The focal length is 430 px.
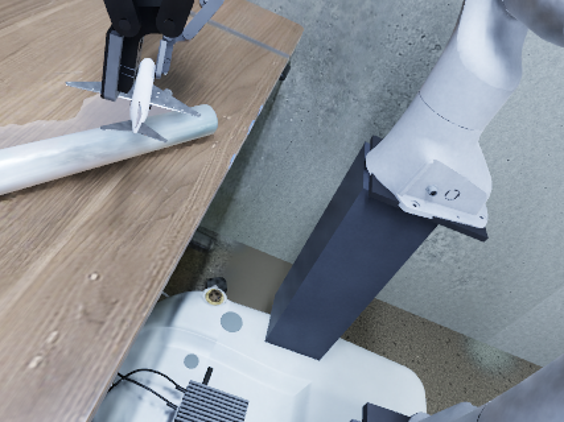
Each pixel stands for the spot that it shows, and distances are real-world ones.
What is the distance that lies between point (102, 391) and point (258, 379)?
65.9cm

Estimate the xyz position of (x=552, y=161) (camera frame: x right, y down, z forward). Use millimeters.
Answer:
(751, -137, 1188)

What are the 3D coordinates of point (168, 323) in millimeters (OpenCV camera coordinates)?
(-252, 251, 955)

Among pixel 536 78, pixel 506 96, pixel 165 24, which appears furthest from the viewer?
pixel 536 78

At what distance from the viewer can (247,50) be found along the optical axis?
883 millimetres

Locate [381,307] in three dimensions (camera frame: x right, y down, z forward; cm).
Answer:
(38.9, 38.1, 168.6)

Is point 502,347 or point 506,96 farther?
point 502,347

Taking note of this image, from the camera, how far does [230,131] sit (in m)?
0.67

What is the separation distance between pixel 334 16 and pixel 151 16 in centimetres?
98.5

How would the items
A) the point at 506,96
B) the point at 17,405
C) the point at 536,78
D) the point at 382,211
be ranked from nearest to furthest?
the point at 17,405
the point at 506,96
the point at 382,211
the point at 536,78

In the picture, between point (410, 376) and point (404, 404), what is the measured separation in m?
0.08

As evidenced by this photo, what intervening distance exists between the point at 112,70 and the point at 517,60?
1.802ft

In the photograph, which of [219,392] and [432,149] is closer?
[432,149]

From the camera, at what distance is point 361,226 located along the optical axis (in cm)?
72.4

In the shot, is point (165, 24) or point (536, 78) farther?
point (536, 78)

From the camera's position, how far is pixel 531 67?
41.20 inches

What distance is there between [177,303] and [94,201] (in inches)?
22.18

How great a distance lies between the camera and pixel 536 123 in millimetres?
1130

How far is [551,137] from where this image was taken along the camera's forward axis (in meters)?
1.15

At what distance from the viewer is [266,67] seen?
33.77 inches

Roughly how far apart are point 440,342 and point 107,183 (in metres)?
1.52

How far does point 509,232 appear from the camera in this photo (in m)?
1.37

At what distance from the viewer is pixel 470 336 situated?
5.703ft
